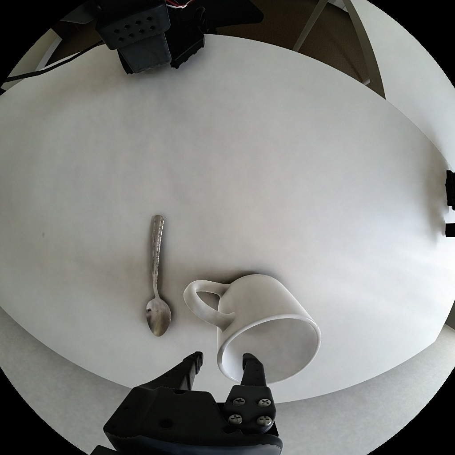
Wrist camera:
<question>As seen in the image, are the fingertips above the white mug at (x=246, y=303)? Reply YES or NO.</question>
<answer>NO</answer>
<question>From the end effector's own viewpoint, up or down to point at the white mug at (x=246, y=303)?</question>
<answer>Up</answer>
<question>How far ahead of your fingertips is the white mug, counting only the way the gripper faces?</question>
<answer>0.3 in</answer>
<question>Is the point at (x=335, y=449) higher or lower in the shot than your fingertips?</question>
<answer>Lower</answer>
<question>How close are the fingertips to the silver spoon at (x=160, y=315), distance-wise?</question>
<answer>4.2 in</answer>
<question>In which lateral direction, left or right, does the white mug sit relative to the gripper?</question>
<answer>Right</answer>
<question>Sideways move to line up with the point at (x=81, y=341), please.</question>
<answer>Left: 9.7 in</answer>
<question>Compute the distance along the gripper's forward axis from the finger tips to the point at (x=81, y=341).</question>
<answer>3.7 in</answer>
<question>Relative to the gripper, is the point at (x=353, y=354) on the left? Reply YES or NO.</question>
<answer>NO</answer>
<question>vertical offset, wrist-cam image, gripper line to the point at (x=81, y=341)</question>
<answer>Down: 3.2 in</answer>
